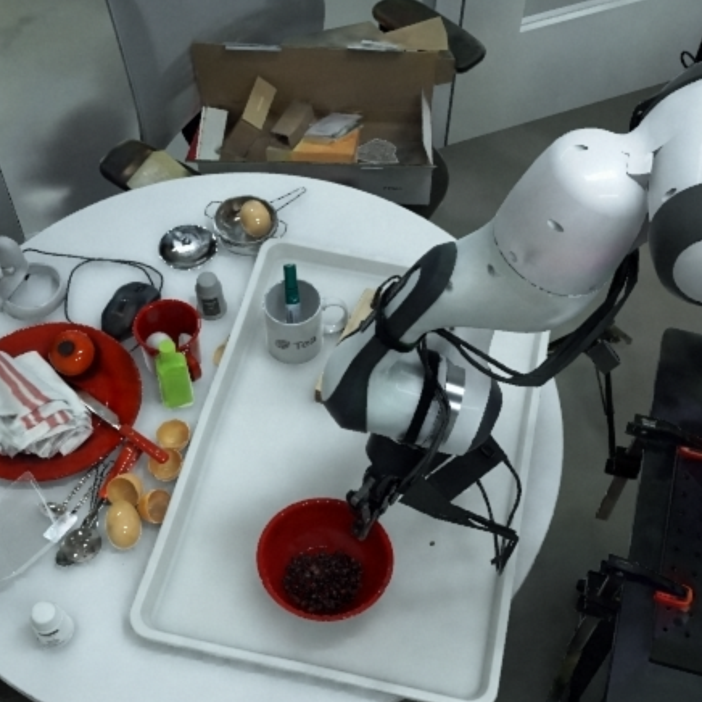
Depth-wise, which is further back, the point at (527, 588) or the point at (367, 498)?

point at (527, 588)

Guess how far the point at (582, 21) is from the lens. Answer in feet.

8.7

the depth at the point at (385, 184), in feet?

6.5

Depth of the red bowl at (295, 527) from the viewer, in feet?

4.3

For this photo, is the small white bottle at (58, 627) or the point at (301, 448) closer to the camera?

small white bottle at (58, 627)

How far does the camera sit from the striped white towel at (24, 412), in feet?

4.5

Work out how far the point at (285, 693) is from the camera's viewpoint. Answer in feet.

4.1

